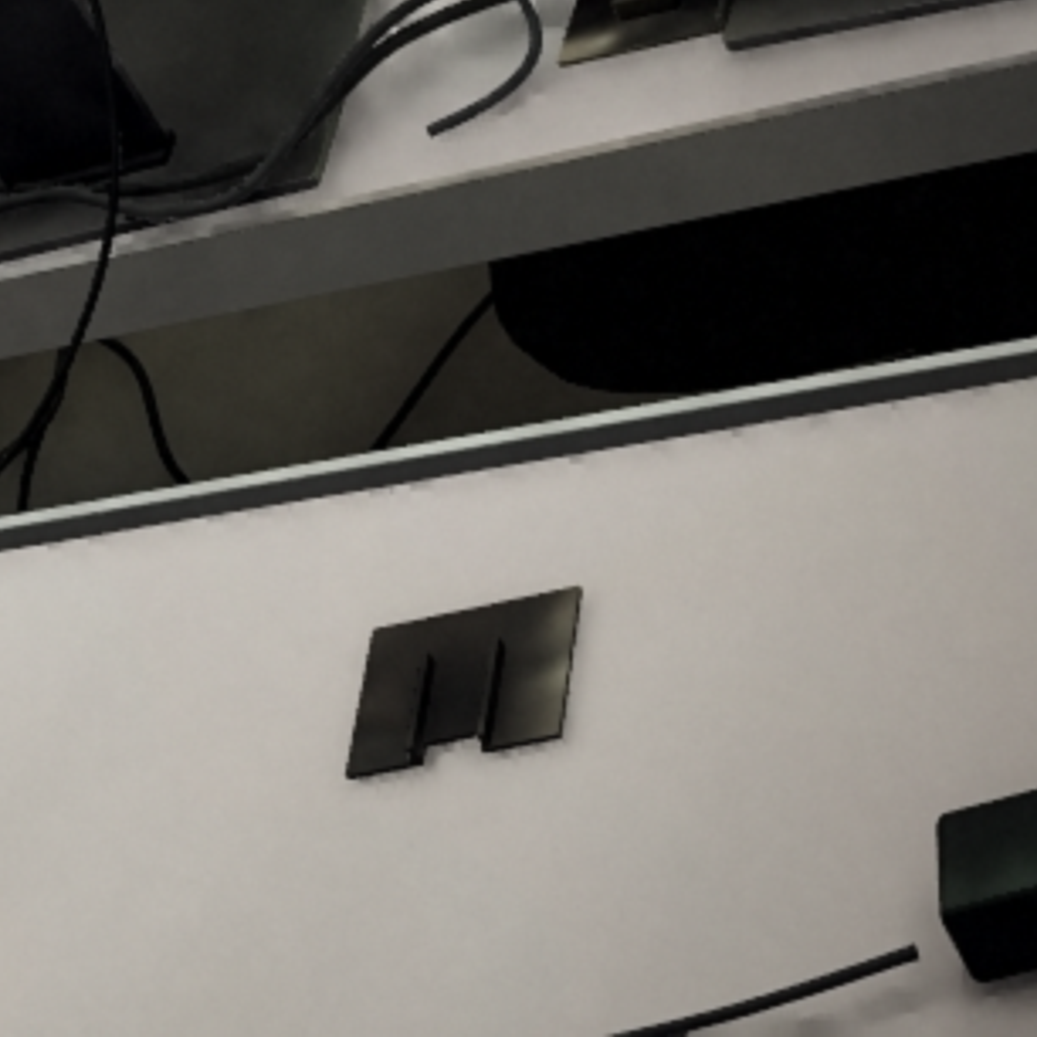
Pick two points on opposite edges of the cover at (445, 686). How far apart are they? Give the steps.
Physical span ≈ 8.0 cm
Endpoints: (359, 704), (572, 661)
Span in the image = √((572 − 359)² + (704 − 661)²) = 217 px
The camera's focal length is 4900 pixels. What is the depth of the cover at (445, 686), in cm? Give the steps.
Depth = focal length × physical span ÷ span in the image = 4900 × 8.0 ÷ 217 = 180.6 cm
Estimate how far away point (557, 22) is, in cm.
200.7
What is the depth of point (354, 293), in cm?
328.4
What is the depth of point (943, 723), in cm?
158.2
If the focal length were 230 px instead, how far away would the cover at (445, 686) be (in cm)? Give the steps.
Depth = focal length × physical span ÷ span in the image = 230 × 8.0 ÷ 217 = 8.5 cm
